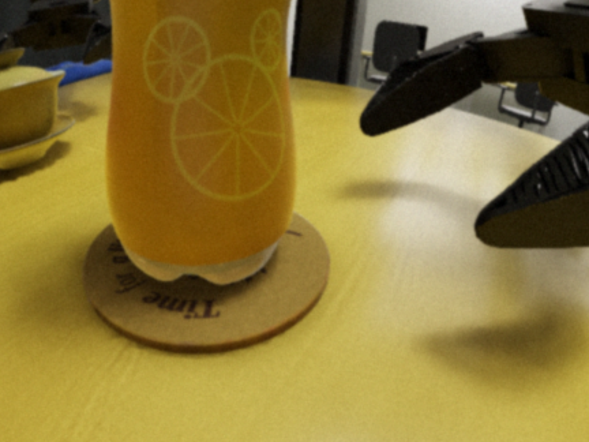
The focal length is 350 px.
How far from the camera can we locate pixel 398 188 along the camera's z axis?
205mm

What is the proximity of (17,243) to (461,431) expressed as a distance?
0.182 meters

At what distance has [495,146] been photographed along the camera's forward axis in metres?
0.337

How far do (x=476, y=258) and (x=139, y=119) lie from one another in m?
0.144

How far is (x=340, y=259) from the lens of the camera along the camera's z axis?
13.8cm

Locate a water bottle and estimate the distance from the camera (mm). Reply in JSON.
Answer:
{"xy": [191, 175], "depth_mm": 83}

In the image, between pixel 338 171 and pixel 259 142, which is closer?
pixel 259 142

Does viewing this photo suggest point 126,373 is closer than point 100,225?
Yes

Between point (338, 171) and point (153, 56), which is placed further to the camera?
point (338, 171)

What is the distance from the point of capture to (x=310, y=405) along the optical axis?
8.1cm

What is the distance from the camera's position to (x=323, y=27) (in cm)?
70.3

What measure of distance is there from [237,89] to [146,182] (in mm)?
33

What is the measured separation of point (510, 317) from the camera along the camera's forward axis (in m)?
0.111

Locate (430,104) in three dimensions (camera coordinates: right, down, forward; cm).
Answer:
(7.2, -6.2, 16.9)

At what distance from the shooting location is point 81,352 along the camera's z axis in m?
0.085

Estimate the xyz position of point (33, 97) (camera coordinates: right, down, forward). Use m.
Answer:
(-0.171, -0.080, 0.175)

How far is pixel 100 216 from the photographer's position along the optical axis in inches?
5.96
